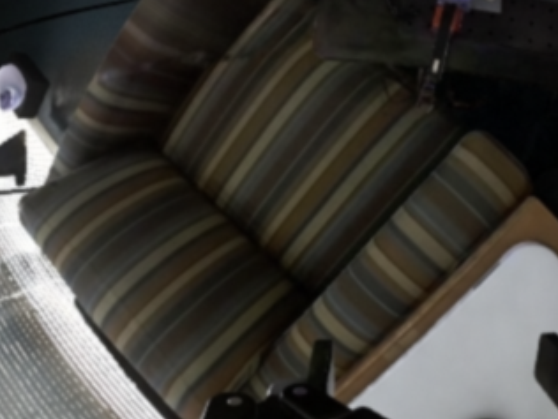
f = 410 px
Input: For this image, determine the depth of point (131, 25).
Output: Approximately 29.8in.
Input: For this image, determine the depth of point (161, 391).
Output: Approximately 25.6in.
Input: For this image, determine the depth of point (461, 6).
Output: Approximately 16.3in.
